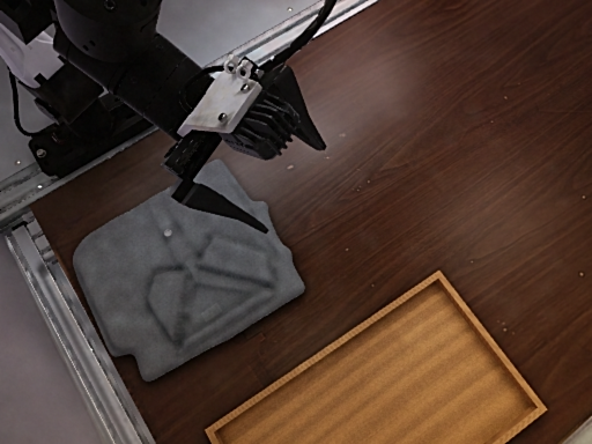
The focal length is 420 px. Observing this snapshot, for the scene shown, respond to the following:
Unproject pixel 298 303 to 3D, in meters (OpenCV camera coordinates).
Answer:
(0.004, 0.115, 0.591)

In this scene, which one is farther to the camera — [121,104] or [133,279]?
[121,104]

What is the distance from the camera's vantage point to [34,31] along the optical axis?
0.291 meters

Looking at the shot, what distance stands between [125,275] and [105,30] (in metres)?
0.427

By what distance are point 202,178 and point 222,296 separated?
18.1 cm

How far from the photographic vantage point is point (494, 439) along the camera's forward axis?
513mm

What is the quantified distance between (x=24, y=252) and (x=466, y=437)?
0.694m

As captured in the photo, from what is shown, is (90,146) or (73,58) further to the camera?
(90,146)

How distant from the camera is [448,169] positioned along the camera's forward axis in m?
0.657

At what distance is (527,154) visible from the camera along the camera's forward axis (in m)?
0.663

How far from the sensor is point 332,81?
28.12 inches

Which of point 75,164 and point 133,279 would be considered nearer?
point 133,279

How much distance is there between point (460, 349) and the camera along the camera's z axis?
22.03 inches

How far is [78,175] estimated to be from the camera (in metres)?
0.664

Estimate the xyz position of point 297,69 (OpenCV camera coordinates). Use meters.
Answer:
(0.003, -0.263, 0.723)

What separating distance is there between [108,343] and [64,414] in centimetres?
9.4

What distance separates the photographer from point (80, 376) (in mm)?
601
